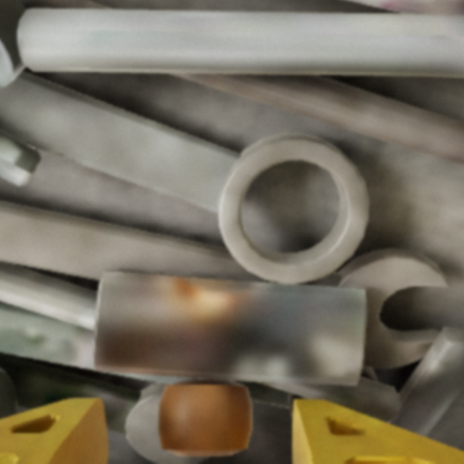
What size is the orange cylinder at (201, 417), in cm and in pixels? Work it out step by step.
Real span ≈ 1.5 cm
Edge pixels: (158, 417), (252, 417)
Apparent span = 252 − 158 = 94 px
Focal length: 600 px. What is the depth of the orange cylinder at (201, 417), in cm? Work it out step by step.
Depth = focal length × real span / apparent span = 600 × 1.5 / 94 = 9.6 cm
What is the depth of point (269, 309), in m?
0.10
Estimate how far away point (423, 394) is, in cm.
10.9
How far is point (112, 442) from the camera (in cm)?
12.6
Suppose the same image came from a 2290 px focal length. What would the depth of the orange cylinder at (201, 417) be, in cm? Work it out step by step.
Depth = focal length × real span / apparent span = 2290 × 1.5 / 94 = 36.5 cm
